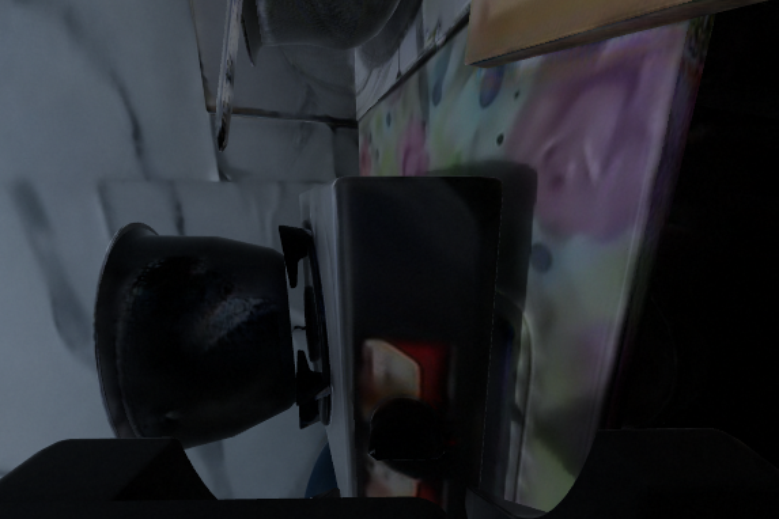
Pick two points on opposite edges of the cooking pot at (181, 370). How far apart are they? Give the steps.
Physical span ~ 18.0 cm
Edge pixels: (184, 235), (204, 444)
Apparent span = sqrt((204 - 184)**2 + (444 - 235)**2) = 210 px
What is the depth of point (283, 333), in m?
0.276
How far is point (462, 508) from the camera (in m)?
0.199
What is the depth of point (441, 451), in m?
0.167
